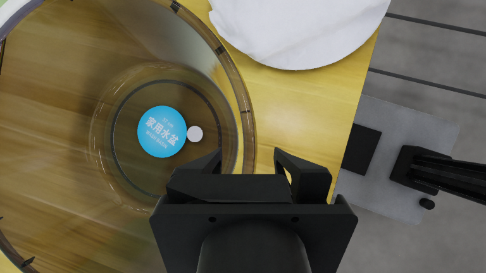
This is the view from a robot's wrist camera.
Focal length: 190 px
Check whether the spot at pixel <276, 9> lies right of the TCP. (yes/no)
yes
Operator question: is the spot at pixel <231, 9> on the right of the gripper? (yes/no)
no
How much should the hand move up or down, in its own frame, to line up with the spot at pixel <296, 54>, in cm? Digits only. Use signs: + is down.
-7.8
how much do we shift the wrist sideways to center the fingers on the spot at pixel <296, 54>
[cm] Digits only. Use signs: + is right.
+8.0
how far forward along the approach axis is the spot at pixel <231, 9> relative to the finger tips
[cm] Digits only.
15.8
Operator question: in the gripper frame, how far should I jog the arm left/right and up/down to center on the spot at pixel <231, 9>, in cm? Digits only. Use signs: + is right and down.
(-2.1, -13.7)
